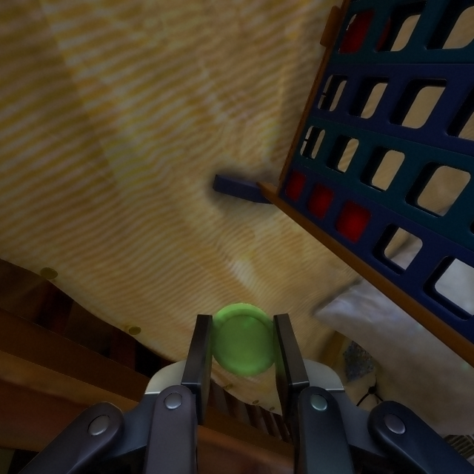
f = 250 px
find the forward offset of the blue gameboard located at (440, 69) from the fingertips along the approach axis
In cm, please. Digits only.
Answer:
4.7
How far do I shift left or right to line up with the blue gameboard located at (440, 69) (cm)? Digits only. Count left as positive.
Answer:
-9.5
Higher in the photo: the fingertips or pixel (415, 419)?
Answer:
the fingertips
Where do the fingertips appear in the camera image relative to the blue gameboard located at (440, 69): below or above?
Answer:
below
